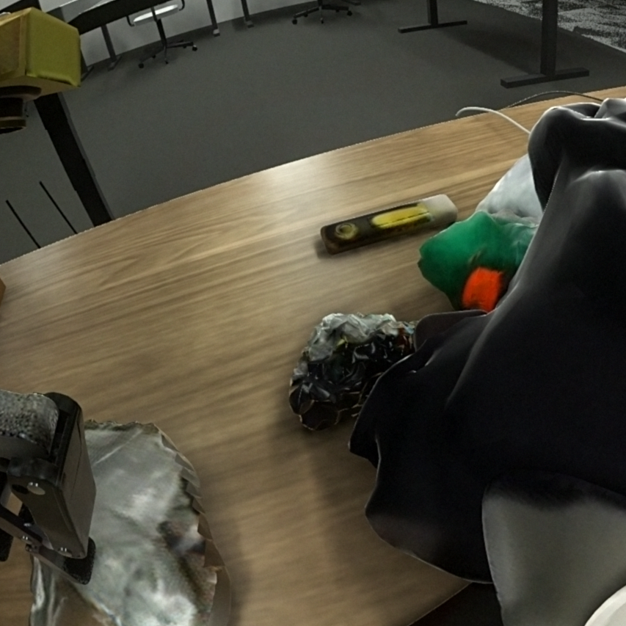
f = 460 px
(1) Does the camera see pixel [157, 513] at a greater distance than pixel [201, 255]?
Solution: no
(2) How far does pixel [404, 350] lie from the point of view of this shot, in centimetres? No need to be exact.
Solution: 23 centimetres
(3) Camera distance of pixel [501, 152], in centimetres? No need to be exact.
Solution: 40 centimetres
